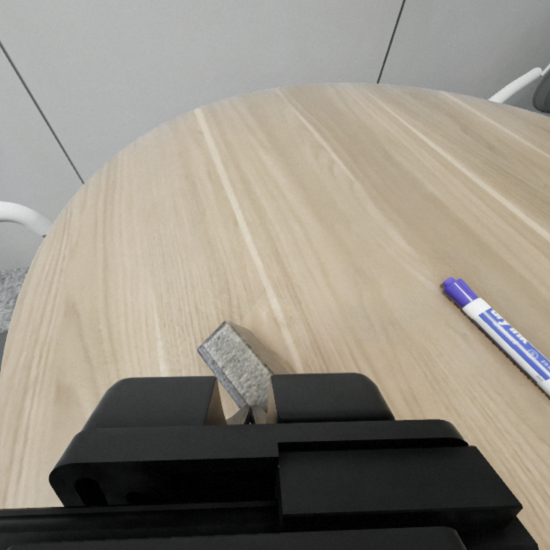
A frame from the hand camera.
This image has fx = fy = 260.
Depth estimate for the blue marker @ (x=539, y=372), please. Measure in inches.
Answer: Estimated at 8.4 in.
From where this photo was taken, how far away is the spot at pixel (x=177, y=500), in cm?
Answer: It's about 3.9 cm away.
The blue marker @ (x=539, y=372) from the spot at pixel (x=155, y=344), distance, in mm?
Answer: Looks like 310 mm.
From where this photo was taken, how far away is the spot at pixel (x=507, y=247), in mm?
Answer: The camera is 319 mm from the spot at pixel (x=507, y=247).
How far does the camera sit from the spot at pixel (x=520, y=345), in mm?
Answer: Somewhere near 222 mm.
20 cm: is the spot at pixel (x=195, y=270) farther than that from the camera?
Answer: yes
